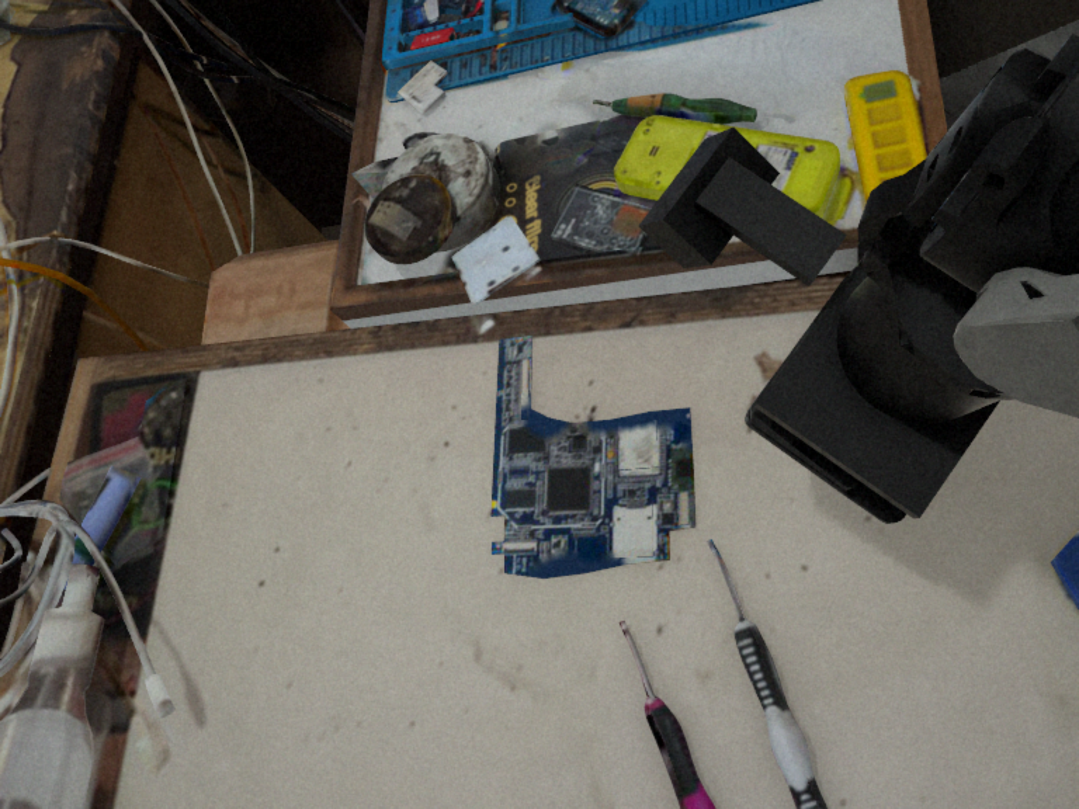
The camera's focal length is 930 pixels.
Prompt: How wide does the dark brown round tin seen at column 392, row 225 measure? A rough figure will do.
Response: about 5 cm

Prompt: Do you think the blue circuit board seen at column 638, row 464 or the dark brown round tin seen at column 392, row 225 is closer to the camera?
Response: the blue circuit board

